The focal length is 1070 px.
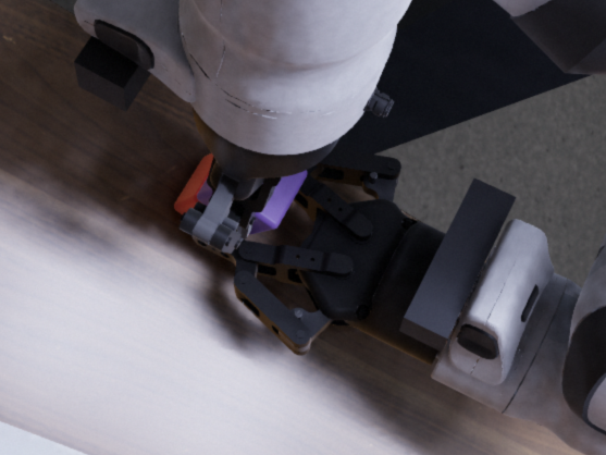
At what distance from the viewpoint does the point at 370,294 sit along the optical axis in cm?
62.9

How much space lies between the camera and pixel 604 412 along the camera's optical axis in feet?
1.784

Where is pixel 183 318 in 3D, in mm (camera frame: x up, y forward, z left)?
(-57, 666, 75)

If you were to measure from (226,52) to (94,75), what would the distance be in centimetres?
9.4

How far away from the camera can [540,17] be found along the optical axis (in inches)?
15.18

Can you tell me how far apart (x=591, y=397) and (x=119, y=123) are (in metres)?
0.325

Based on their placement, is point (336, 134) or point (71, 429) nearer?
point (336, 134)

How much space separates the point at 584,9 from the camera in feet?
1.209

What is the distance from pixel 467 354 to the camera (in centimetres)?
58.8

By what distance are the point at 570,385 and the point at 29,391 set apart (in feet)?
1.003

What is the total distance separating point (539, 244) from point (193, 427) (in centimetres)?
24.4

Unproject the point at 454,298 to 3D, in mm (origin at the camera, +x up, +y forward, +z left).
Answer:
(-37, 559, -79)

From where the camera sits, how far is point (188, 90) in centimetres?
44.3

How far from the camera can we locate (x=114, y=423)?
0.639m

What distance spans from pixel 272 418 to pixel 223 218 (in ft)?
0.655

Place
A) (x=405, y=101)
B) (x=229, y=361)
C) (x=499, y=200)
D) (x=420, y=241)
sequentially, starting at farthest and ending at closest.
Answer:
1. (x=405, y=101)
2. (x=229, y=361)
3. (x=420, y=241)
4. (x=499, y=200)

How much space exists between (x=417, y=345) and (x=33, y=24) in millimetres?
301

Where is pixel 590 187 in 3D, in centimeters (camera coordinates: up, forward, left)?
(7.2, 194.8, -52.2)

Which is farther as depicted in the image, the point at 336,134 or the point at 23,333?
the point at 23,333

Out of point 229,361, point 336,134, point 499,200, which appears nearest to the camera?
point 336,134

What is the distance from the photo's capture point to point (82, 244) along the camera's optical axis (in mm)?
644

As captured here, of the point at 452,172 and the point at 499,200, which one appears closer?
the point at 499,200

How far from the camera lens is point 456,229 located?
574mm
